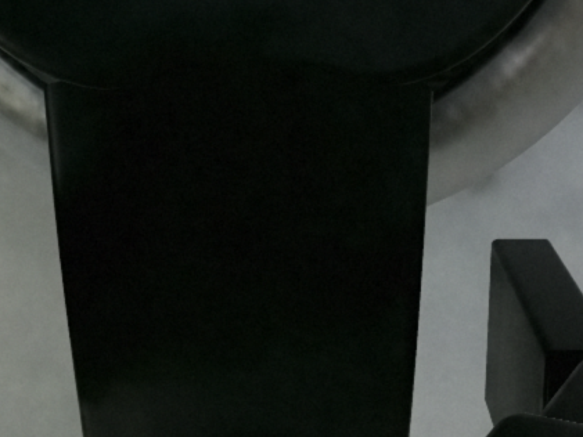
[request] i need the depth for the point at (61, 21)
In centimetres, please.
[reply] roughly 12.7 centimeters
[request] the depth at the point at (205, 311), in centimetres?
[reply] roughly 13.5 centimeters
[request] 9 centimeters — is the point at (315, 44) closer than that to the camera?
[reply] no
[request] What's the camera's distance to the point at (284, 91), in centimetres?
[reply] roughly 12.8 centimeters
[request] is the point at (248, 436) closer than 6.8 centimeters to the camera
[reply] no
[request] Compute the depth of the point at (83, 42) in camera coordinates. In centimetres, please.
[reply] roughly 12.7 centimeters
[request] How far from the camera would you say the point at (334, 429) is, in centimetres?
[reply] roughly 14.0 centimeters
